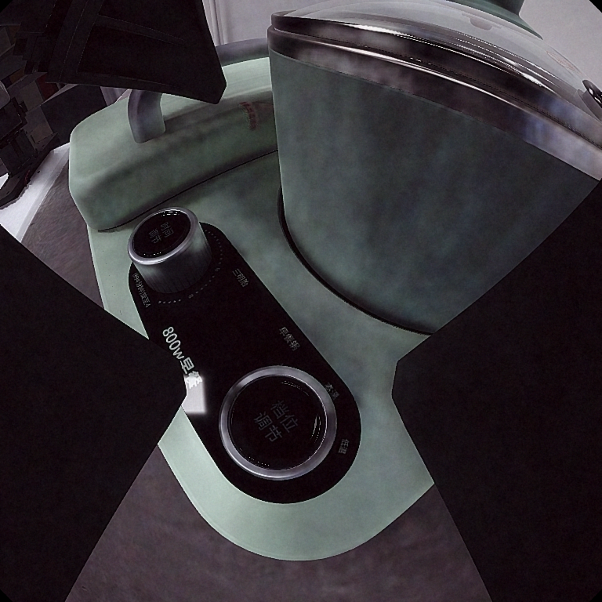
pixel column 307, row 53 depth (cm) = 4.9
measured depth of pixel column 181, row 227 (cm) = 10.6
less depth (pixel column 396, row 491 vs pixel column 242, row 89) = pixel column 396, row 491
depth at pixel column 35, row 203 (cm) = 25.4
pixel column 310, row 148 compared to pixel column 12, row 192, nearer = pixel column 310, row 148
pixel column 181, row 227 / pixel column 396, row 491 distance (cm) = 12.5
Euclidean distance pixel column 35, row 203 to pixel column 242, row 89 (cm) = 33.4
